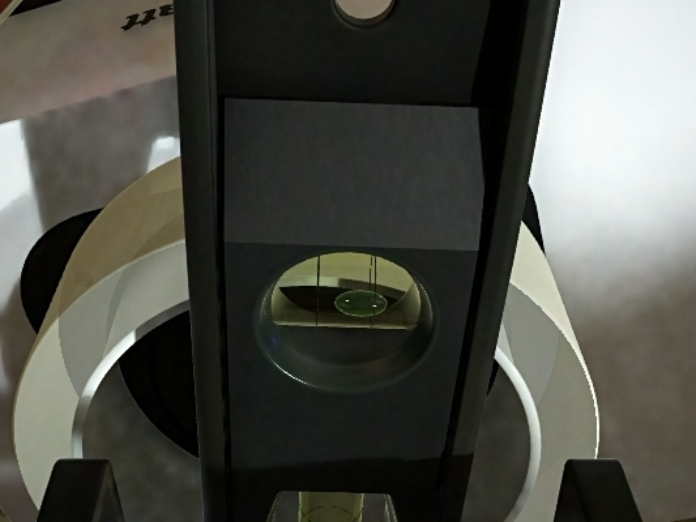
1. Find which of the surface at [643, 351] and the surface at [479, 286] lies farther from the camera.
The surface at [643, 351].
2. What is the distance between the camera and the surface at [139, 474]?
The camera is 16.7cm from the surface at [139, 474].
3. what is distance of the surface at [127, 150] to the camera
14.3cm, roughly.
